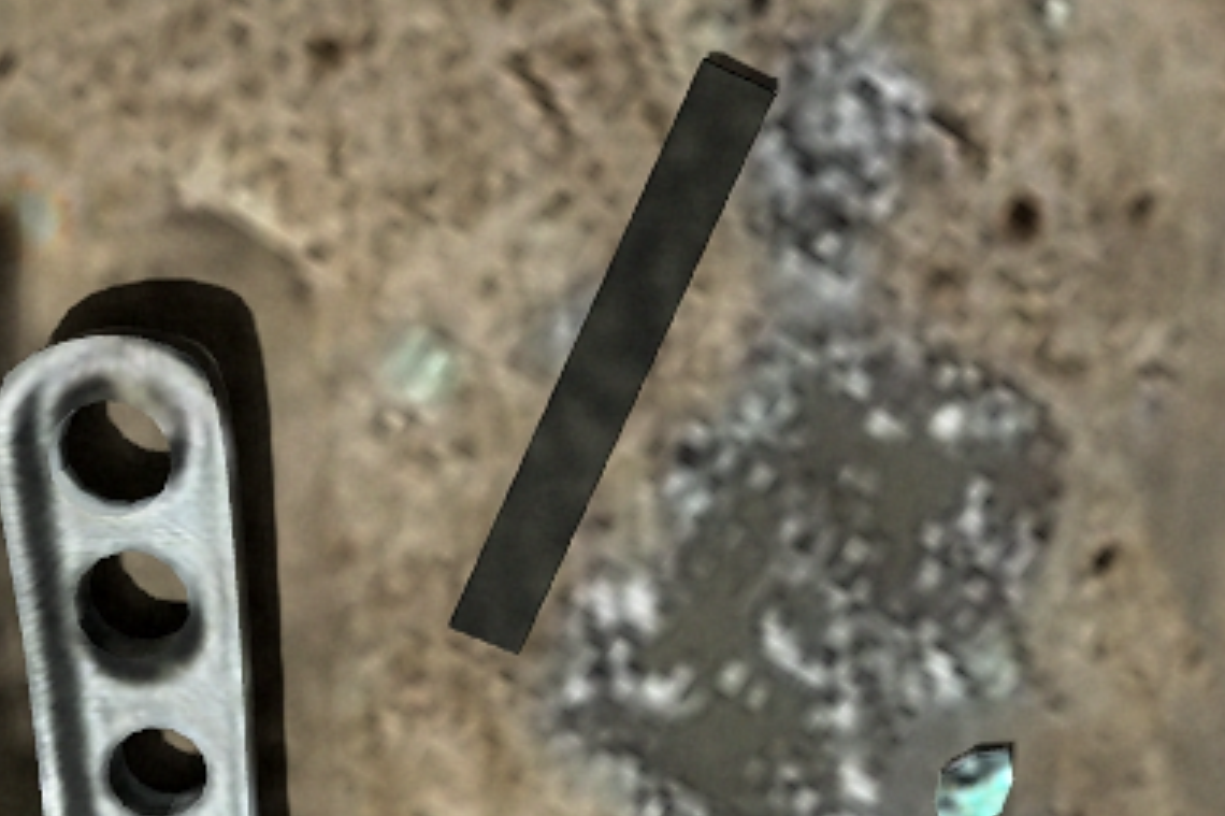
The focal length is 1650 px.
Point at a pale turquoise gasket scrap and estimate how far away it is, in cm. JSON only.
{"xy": [978, 782], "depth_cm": 23.9}
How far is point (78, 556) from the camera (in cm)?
21.6
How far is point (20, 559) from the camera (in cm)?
21.5
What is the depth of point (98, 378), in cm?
21.1
